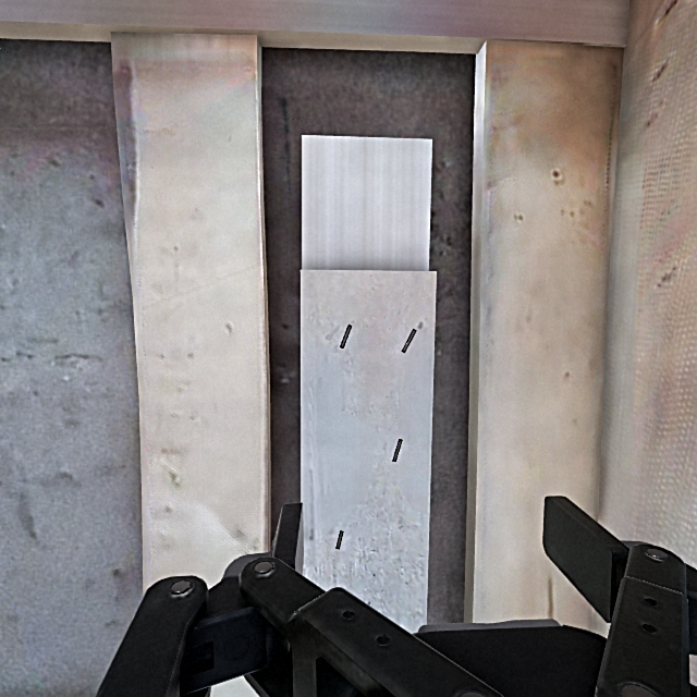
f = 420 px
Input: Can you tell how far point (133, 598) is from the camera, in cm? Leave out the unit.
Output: 31.2
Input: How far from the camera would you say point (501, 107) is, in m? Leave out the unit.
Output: 0.255
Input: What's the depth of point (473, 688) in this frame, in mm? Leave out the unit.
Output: 64
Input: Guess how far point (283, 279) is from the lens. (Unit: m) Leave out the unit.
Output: 0.298
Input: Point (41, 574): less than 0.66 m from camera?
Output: yes
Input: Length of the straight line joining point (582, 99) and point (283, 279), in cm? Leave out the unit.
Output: 22.0
